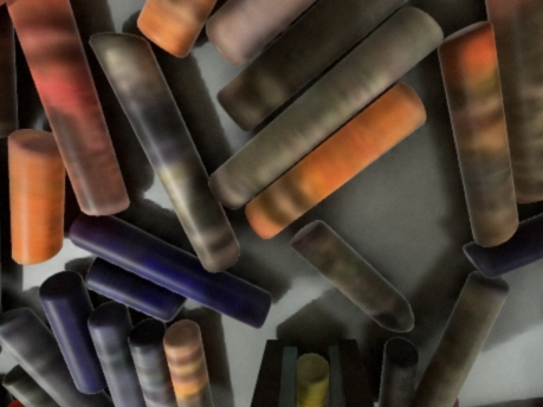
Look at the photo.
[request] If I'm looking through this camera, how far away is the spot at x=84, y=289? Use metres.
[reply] 0.080 metres
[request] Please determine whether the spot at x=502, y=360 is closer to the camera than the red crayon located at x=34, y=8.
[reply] No
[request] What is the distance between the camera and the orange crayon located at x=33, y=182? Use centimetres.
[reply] 6.5 centimetres
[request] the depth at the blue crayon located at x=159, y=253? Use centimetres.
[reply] 7.0 centimetres
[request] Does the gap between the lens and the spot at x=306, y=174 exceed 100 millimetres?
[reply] No
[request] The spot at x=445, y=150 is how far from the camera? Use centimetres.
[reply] 6.2 centimetres
